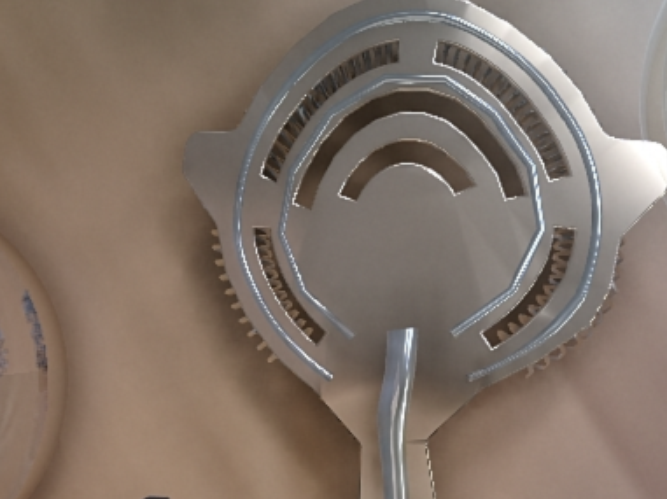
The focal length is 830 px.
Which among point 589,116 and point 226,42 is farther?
point 226,42

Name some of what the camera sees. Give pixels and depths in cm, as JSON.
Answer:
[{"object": "steel cocktail strainer", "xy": [407, 373], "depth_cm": 15.7}]

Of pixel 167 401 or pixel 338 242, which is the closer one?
pixel 338 242

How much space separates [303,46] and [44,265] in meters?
0.076

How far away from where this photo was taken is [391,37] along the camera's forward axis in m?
0.168

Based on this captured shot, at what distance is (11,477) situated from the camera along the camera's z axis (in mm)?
168

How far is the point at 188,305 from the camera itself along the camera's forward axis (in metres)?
0.188

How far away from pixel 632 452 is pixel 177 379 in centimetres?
10.3

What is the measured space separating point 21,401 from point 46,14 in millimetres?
88

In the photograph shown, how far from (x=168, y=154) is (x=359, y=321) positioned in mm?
62

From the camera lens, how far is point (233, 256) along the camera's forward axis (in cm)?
16.7

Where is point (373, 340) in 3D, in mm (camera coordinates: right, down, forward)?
(8, 18, 162)

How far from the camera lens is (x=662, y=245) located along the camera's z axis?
185mm

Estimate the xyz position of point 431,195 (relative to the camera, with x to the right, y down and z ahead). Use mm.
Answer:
(19, -11, 165)

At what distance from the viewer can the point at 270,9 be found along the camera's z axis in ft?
0.634

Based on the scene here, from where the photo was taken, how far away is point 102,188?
19.1cm

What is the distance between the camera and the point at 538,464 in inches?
7.16
